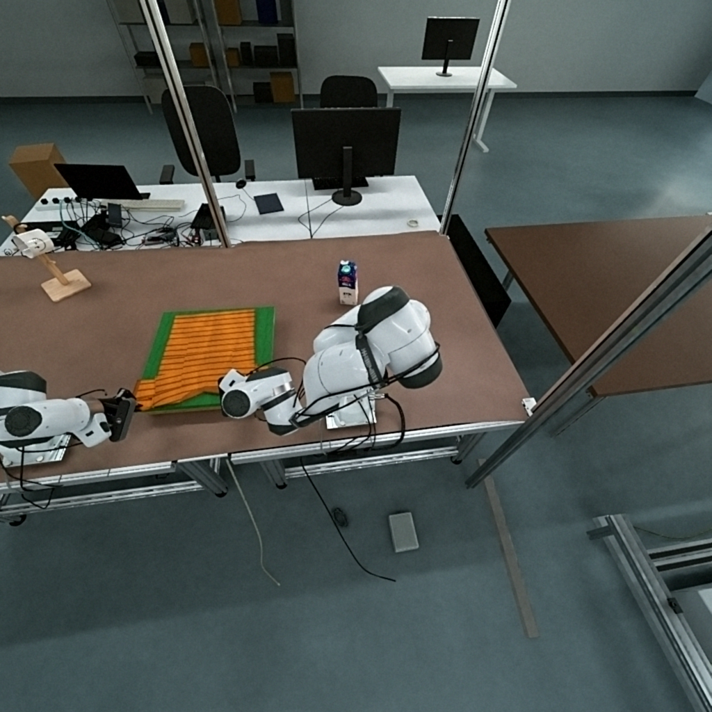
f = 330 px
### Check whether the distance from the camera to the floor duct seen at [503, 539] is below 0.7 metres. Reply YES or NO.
NO

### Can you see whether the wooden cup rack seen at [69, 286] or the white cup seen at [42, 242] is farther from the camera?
The wooden cup rack

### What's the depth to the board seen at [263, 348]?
1.28 metres

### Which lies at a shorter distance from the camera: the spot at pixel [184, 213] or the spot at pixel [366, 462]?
The spot at pixel [366, 462]

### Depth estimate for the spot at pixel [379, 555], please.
1.59 metres

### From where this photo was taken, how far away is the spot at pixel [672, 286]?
0.68 metres

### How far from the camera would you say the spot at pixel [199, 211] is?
1.86 metres

